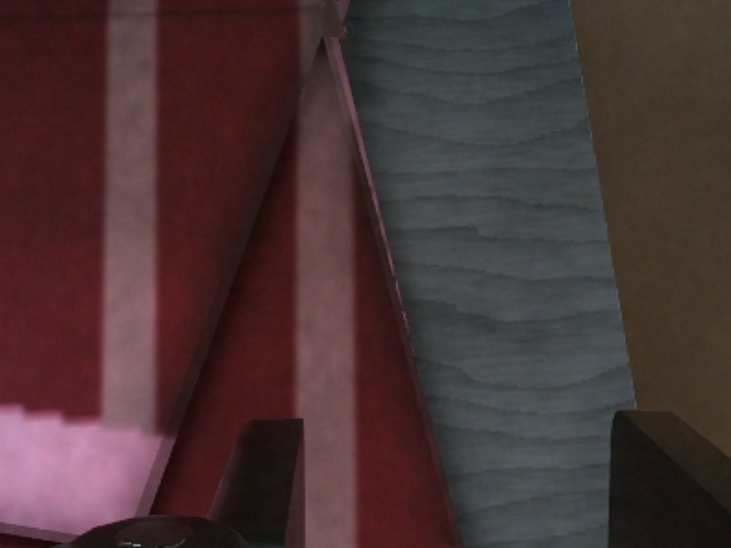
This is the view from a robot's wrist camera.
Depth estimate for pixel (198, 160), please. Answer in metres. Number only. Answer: 0.144
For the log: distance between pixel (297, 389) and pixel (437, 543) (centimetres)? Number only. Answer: 2.6
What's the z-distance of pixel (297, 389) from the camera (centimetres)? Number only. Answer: 14.1
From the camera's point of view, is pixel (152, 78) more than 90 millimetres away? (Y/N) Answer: Y
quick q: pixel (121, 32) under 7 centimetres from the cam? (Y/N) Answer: N
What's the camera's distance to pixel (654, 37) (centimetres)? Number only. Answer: 24.6
